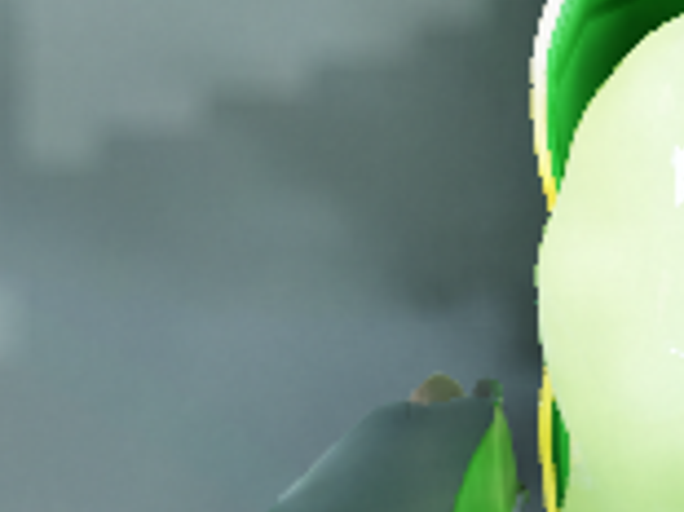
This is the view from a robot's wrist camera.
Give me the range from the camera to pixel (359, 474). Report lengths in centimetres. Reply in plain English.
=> In camera coordinates, pixel (359, 474) has a depth of 14.9 centimetres.
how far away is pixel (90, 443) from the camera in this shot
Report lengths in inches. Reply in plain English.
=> The camera sees pixel (90, 443) at a depth of 7.1 inches.
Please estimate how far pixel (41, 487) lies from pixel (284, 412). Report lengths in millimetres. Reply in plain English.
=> The straight-line distance between pixel (41, 487) and pixel (284, 412) is 18 millimetres.
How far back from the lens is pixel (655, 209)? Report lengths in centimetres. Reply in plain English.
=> The distance from the camera to pixel (655, 209) is 12.4 centimetres.
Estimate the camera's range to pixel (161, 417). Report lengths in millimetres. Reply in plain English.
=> The estimated depth of pixel (161, 417) from the camera is 179 millimetres.
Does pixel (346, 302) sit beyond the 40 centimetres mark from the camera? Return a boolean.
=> False
